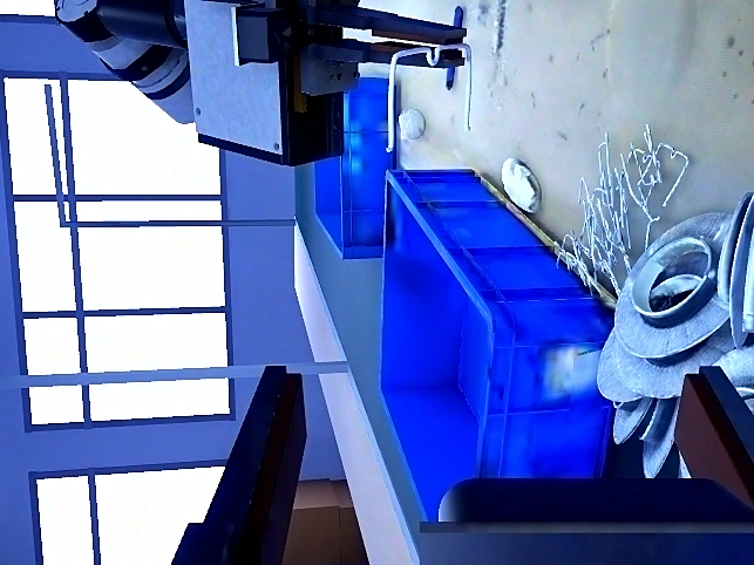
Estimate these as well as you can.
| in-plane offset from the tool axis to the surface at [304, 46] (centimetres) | 7.3 left and 0.6 up |
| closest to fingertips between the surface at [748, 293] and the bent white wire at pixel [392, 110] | bent white wire at pixel [392, 110] |
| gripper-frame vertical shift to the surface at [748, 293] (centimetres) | 10.9 down |
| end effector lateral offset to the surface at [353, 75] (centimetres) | 5.0 left |
